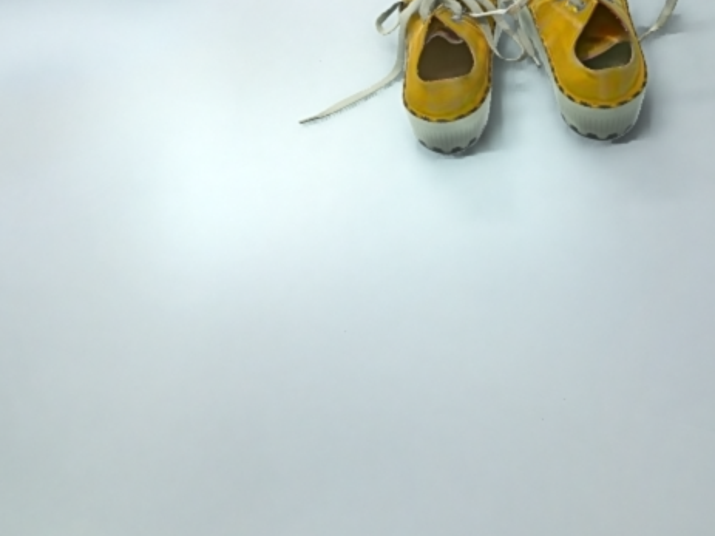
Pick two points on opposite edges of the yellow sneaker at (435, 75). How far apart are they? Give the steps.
Actual size ≈ 6.4 cm
Edge pixels: (404, 74), (492, 77)
Size in pixels = √((492 − 404)² + (77 − 74)²) = 88 px
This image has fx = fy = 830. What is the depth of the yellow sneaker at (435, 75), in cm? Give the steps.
Distance from the camera = focal length × actual size / size in pixels = 830 × 6.4 / 88 = 60.4 cm
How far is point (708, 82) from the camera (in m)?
0.61
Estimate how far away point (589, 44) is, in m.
0.61
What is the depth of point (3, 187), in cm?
67.8
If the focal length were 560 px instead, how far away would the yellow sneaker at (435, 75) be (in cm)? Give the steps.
Distance from the camera = focal length × actual size / size in pixels = 560 × 6.4 / 88 = 40.7 cm
